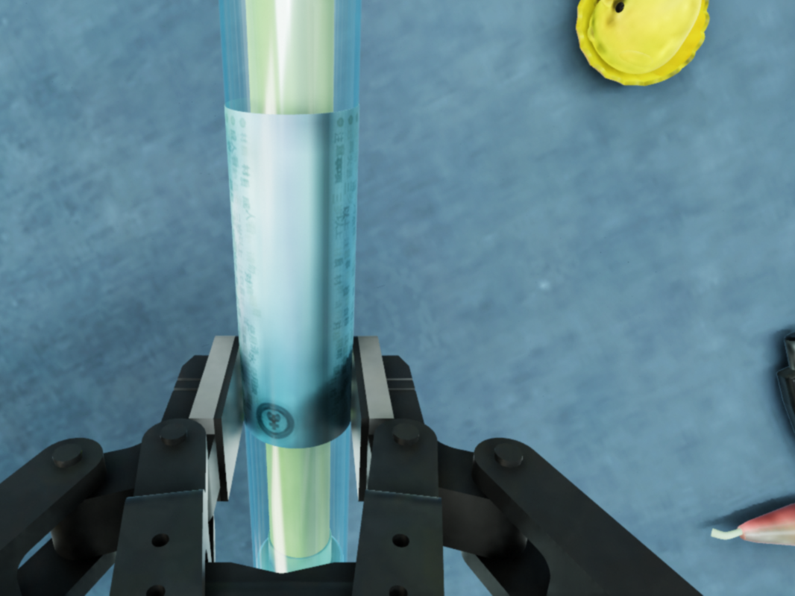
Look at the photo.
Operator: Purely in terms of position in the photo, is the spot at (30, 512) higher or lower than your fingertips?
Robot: In the photo, the spot at (30, 512) appears lower than the fingertips.
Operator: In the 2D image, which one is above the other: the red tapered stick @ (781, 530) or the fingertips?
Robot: The fingertips appear above the red tapered stick @ (781, 530) in the 2D image.
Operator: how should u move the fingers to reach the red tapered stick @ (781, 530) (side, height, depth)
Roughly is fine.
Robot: To get to the red tapered stick @ (781, 530): 20cm to the right, 12cm down and 6cm forward.
